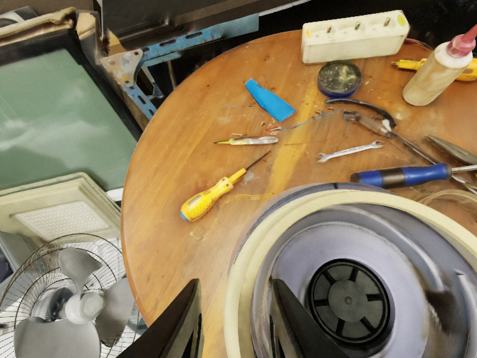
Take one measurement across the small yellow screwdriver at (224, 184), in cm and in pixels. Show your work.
Physical size ≈ 16.4 cm
Opposite edges: (182, 217), (271, 150)
Size in pixels = sqrt((271 - 182)^2 + (217 - 150)^2) = 111 px
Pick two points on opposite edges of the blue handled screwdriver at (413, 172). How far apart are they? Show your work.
Physical size ≈ 2.7 cm
Opposite edges: (412, 164), (415, 186)
Size in pixels = sqrt((415 - 412)^2 + (186 - 164)^2) = 22 px
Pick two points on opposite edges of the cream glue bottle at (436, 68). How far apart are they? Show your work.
Physical size ≈ 4.4 cm
Opposite edges: (427, 59), (451, 83)
Size in pixels = sqrt((451 - 427)^2 + (83 - 59)^2) = 34 px
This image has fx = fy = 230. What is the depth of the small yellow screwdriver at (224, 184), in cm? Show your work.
Depth = focal length * physical size / size in pixels = 230 * 16.4 / 111 = 34.0 cm
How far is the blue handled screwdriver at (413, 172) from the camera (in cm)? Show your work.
Depth = focal length * physical size / size in pixels = 230 * 2.7 / 22 = 28.2 cm
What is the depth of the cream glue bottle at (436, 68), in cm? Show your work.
Depth = focal length * physical size / size in pixels = 230 * 4.4 / 34 = 29.8 cm
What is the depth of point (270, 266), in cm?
13.6
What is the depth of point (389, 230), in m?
0.13
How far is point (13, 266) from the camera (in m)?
0.74
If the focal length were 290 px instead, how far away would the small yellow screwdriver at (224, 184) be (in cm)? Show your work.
Depth = focal length * physical size / size in pixels = 290 * 16.4 / 111 = 42.8 cm
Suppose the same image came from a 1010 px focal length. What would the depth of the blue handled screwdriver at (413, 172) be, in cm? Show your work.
Depth = focal length * physical size / size in pixels = 1010 * 2.7 / 22 = 124.0 cm
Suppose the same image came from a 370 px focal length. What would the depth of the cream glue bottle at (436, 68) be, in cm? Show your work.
Depth = focal length * physical size / size in pixels = 370 * 4.4 / 34 = 47.9 cm
